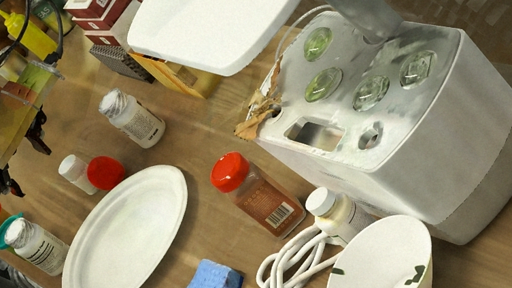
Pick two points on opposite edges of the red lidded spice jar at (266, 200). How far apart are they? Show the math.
Real size ≈ 5.0 cm
Edges: (252, 218), (280, 184)
Size in pixels = sqrt((280 - 252)^2 + (218 - 184)^2) = 44 px
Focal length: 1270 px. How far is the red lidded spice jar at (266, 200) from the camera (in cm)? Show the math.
Depth = focal length * real size / size in pixels = 1270 * 5.0 / 44 = 144.3 cm
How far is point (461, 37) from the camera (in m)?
1.134
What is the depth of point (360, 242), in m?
1.230
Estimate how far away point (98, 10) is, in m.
1.755
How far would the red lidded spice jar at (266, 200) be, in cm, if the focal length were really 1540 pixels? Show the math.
Depth = focal length * real size / size in pixels = 1540 * 5.0 / 44 = 175.0 cm
